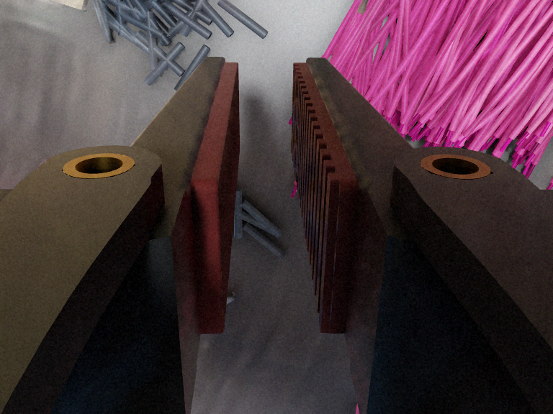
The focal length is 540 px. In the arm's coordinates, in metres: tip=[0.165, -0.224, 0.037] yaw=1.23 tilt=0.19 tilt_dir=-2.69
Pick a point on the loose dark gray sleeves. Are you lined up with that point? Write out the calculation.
Loose dark gray sleeves: at (135, 8)
Spot straight below the gripper: (291, 80)
Offset right in the picture ~ -0.057 m
Offset up in the picture ~ 0.025 m
Picture right, in the arm's axes = (cos(yaw), sin(yaw)) = (cos(1.23), sin(1.23)) = (0.334, 0.942)
Picture up, in the arm's axes = (-sin(yaw), cos(yaw)) = (-0.942, 0.334)
Move = offset right * picture right + offset up * picture up = -0.057 * (0.334, 0.942) + 0.025 * (-0.942, 0.334) = (-0.043, -0.045) m
New position = tip + move = (0.165, -0.224) + (-0.043, -0.045) = (0.122, -0.269) m
Distance to move = sqrt((-0.043)**2 + (-0.045)**2) = 0.062 m
Lined up (within 0.02 m)? 0.062 >= 0.02, so no
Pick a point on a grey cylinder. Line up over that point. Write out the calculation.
Grey cylinder: at (273, 246)
Spot straight below the gripper: (291, 80)
Offset right in the picture ~ -0.007 m
Offset up in the picture ~ -0.065 m
Picture right, in the arm's axes = (cos(yaw), sin(yaw)) = (cos(1.23), sin(1.23)) = (0.334, 0.942)
Picture up, in the arm's axes = (-sin(yaw), cos(yaw)) = (-0.942, 0.334)
Move = offset right * picture right + offset up * picture up = -0.007 * (0.334, 0.942) + (-0.065) * (-0.942, 0.334) = (0.059, -0.028) m
New position = tip + move = (0.165, -0.224) + (0.059, -0.028) = (0.224, -0.252) m
Distance to move = sqrt(0.059**2 + (-0.028)**2) = 0.065 m
Already lined up (within 0.02 m)? 0.065 >= 0.02, so no
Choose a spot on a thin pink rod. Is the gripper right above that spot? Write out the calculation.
Thin pink rod: at (422, 120)
Spot straight below the gripper: (291, 80)
Offset right in the picture ~ 0.044 m
Offset up in the picture ~ -0.010 m
Picture right, in the arm's axes = (cos(yaw), sin(yaw)) = (cos(1.23), sin(1.23)) = (0.334, 0.942)
Picture up, in the arm's axes = (-sin(yaw), cos(yaw)) = (-0.942, 0.334)
Move = offset right * picture right + offset up * picture up = 0.044 * (0.334, 0.942) + (-0.010) * (-0.942, 0.334) = (0.024, 0.038) m
New position = tip + move = (0.165, -0.224) + (0.024, 0.038) = (0.189, -0.186) m
Distance to move = sqrt(0.024**2 + 0.038**2) = 0.045 m
Lined up (within 0.02 m)? 0.045 >= 0.02, so no
